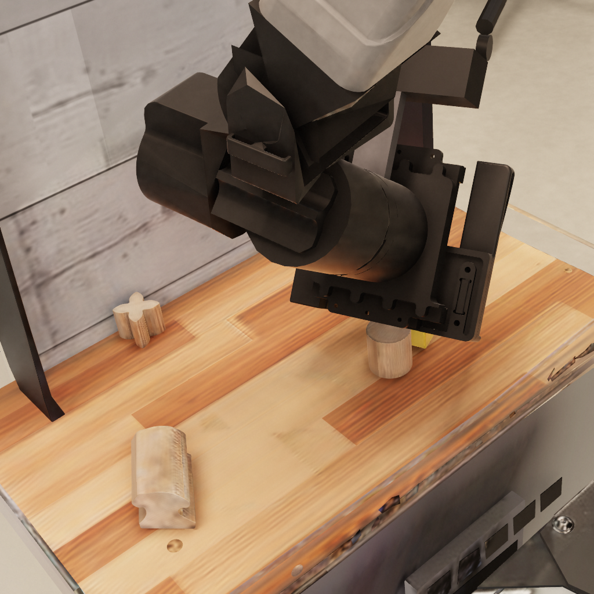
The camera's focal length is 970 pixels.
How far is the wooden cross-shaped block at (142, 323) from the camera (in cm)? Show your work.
True size ≈ 2.9 cm
Edge pixels: (127, 303), (151, 335)
Apparent size = √((151 - 127)² + (335 - 303)²) = 40 px
Depth = focal length · true size / apparent size = 970 · 2.9 / 40 = 70.3 cm
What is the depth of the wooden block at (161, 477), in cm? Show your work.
True size ≈ 5.8 cm
Edge pixels: (157, 426), (165, 528)
Apparent size = √((165 - 157)² + (528 - 426)²) = 102 px
Depth = focal length · true size / apparent size = 970 · 5.8 / 102 = 55.2 cm
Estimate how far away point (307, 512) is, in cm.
54.3
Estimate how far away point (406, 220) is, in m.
0.50
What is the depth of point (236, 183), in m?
0.46
